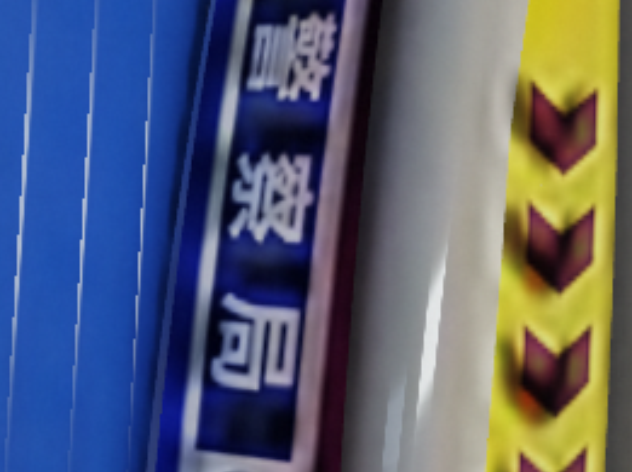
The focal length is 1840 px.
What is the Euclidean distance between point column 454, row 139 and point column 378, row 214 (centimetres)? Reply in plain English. About 0.8 cm, straight-line.
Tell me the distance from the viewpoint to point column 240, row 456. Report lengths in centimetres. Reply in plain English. Maybe 14.3 cm.
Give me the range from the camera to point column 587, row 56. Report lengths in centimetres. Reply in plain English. Somewhere near 14.9 cm.
